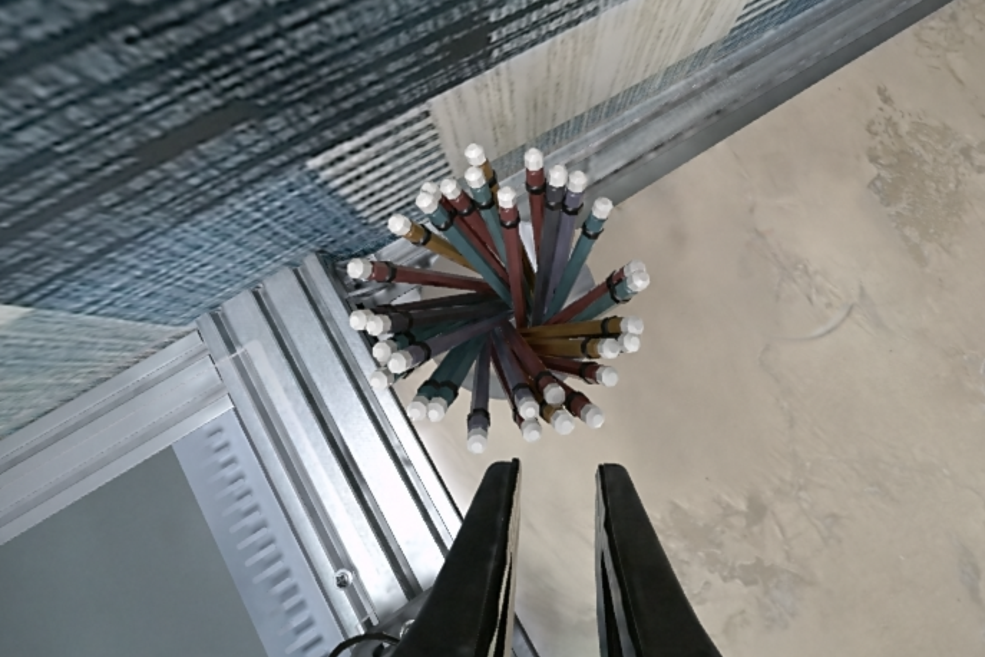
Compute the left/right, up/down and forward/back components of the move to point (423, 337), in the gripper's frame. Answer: Left 5 centimeters, then down 4 centimeters, then forward 9 centimeters
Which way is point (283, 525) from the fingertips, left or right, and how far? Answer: Left 17 centimeters
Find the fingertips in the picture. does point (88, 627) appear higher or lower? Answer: Lower
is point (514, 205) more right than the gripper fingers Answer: No
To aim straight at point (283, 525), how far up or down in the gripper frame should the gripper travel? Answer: Down 21 centimeters
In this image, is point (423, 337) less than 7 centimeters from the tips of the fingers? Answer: No
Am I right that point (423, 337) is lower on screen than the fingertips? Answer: No
